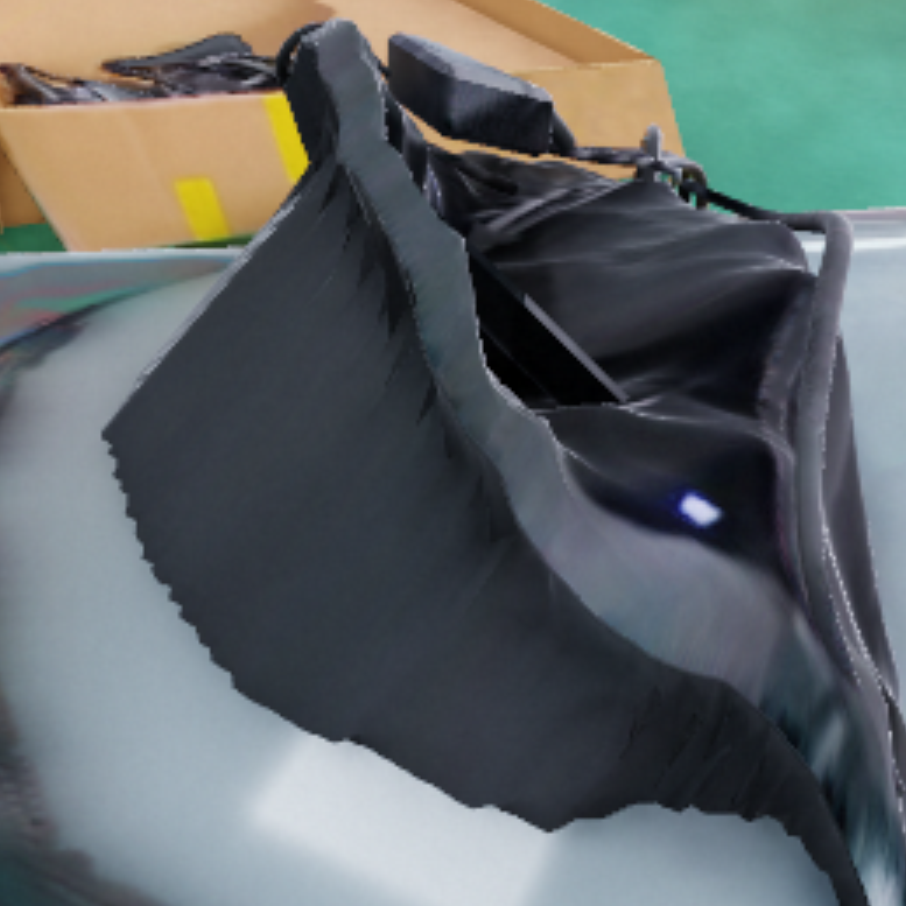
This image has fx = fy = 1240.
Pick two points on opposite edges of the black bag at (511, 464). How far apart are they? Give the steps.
Actual size: about 20.0 cm
Edge pixels: (186, 314), (887, 639)
Size in the image = sqrt((887 - 186)^2 + (639 - 314)^2) = 773 px
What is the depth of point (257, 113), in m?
1.76
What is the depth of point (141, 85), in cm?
190.1
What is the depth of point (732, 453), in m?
0.27
